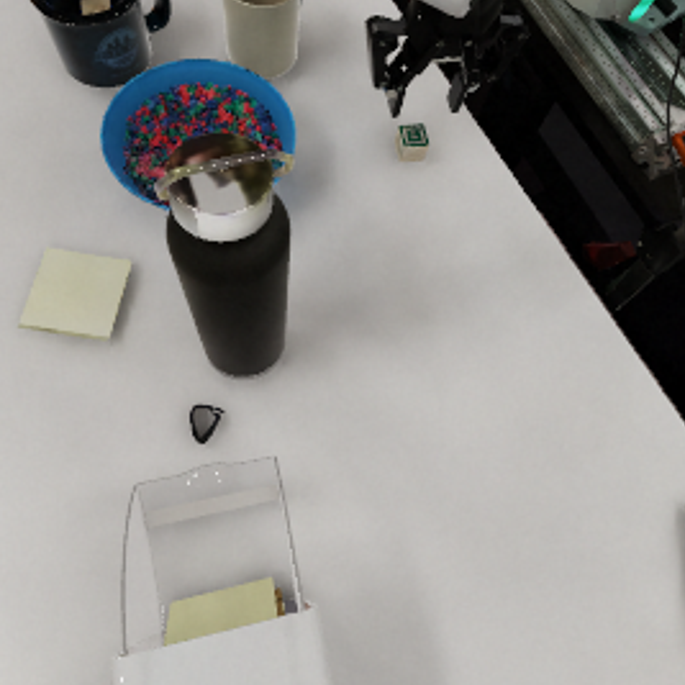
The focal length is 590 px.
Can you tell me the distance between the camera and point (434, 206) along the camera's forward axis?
2.021 feet

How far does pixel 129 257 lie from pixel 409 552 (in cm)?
36.6

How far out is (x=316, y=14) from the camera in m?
0.687

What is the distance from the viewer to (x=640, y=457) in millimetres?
551

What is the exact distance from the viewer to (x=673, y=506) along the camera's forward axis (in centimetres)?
54.0

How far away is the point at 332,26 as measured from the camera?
68.3 centimetres

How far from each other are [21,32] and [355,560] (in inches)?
25.48

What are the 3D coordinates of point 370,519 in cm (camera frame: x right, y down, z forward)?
(2.6, 14.3, 51.1)

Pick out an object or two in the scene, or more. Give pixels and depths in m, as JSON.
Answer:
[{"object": "dark blue mug", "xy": [98, 55], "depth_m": 0.576}, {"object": "black water bottle", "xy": [250, 311], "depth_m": 0.383}]

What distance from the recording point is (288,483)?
1.685ft

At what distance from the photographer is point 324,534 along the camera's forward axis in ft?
1.652

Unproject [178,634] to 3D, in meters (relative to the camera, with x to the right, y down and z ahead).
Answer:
(-0.110, 0.194, 0.426)

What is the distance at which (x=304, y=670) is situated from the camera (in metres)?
0.348
